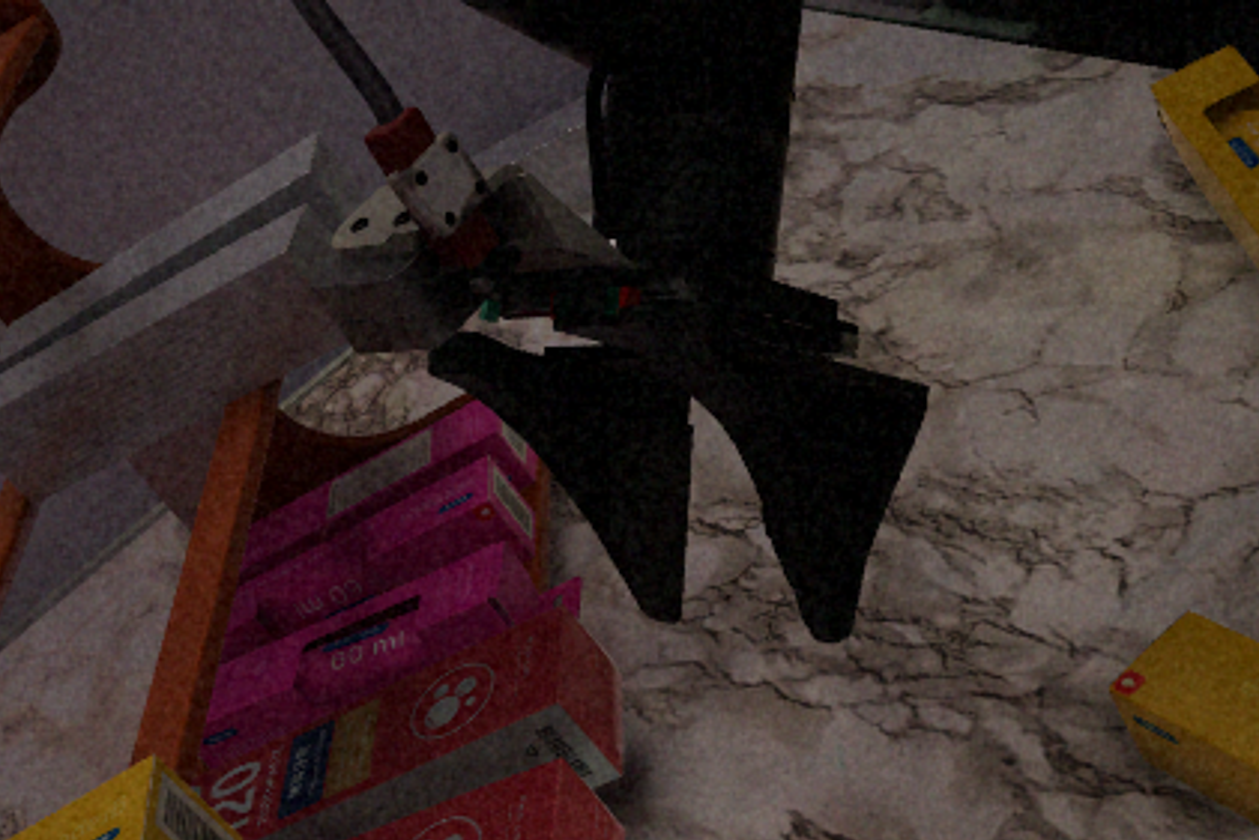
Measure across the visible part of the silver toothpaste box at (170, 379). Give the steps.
Real size ≈ 5.5 cm
Endpoints: (128, 302), (194, 421)
Size in pixels = √((194 - 128)² + (421 - 302)²) = 136 px
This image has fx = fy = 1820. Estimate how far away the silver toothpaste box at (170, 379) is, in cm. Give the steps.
Distance = focal length · real size / size in pixels = 1820 · 5.5 / 136 = 73.6 cm
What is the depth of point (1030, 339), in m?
0.75
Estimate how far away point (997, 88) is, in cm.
91.2
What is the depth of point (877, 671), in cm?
65.3
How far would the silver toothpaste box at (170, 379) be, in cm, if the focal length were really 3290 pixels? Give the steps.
Distance = focal length · real size / size in pixels = 3290 · 5.5 / 136 = 133.1 cm
